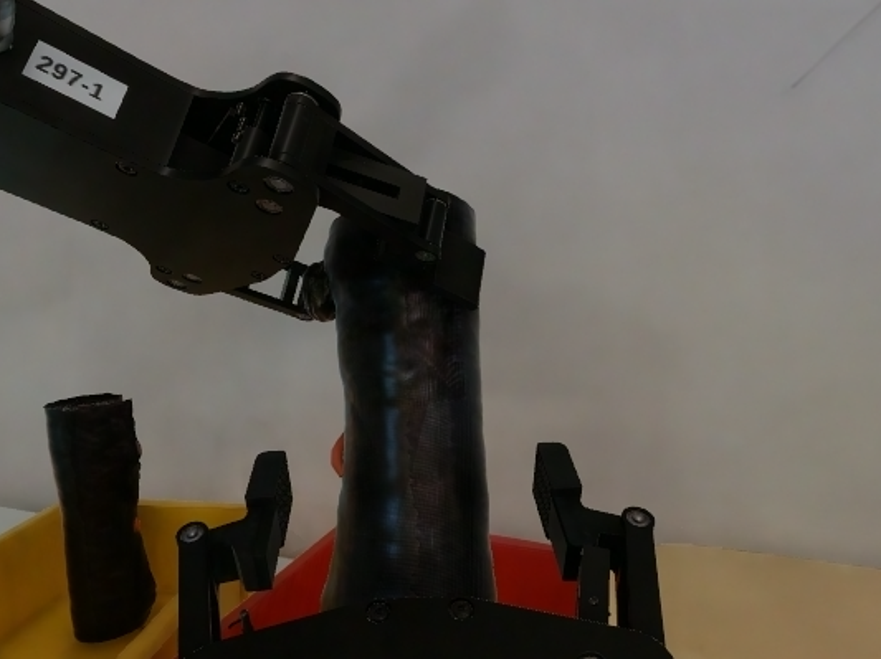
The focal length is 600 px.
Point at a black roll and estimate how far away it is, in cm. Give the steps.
Position in the image: (95, 565)
Opposite edges: (87, 394), (119, 637)
Size in the image = sqrt((119 - 87)^2 + (637 - 394)^2) = 245 px
Physical size: about 16.7 cm
Distance = focal length * physical size / size in the image = 600 * 16.7 / 245 = 40.9 cm
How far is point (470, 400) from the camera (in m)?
0.17
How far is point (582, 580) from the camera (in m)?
0.13
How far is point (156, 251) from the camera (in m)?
0.17
